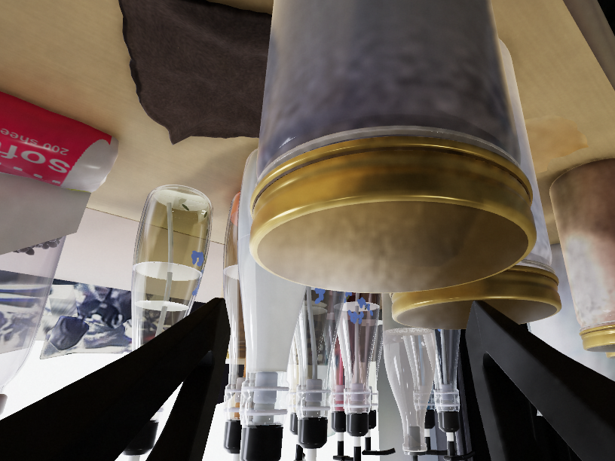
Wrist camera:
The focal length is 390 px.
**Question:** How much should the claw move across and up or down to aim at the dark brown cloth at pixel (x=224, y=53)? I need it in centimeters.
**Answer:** Jog 8.2 centimetres to the left and 4.7 centimetres up.

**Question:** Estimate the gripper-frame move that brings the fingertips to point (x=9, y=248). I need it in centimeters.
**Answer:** Using the gripper's own axes, the move from the fingertips to point (x=9, y=248) is 27.2 centimetres to the left, 9.3 centimetres down and 18.0 centimetres forward.

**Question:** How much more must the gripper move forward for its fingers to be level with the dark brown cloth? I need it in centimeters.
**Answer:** The dark brown cloth: 20.2 centimetres.

